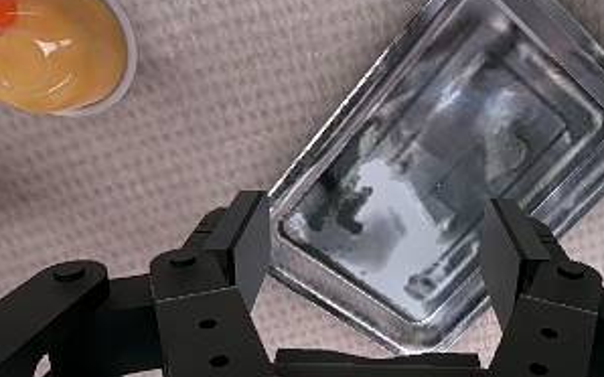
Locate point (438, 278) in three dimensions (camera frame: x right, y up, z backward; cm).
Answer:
(10.3, -6.7, -41.5)

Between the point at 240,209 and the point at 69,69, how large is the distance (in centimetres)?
22.8

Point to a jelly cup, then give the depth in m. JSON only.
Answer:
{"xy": [78, 55], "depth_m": 0.328}

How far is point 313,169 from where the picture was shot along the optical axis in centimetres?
37.8

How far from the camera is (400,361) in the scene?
8.5 centimetres

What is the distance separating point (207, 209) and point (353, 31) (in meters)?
0.155

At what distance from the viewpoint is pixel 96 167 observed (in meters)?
0.400

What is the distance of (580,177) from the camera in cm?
37.1

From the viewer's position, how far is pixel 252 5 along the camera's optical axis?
35.1 centimetres

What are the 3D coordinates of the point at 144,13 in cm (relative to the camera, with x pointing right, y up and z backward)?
(-8.9, 10.3, -35.9)

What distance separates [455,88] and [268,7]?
0.125 m

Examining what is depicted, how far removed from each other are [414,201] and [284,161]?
0.093 m

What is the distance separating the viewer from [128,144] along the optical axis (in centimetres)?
39.2

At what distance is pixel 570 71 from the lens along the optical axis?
34.9 centimetres

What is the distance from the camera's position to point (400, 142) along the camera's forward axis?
0.377m
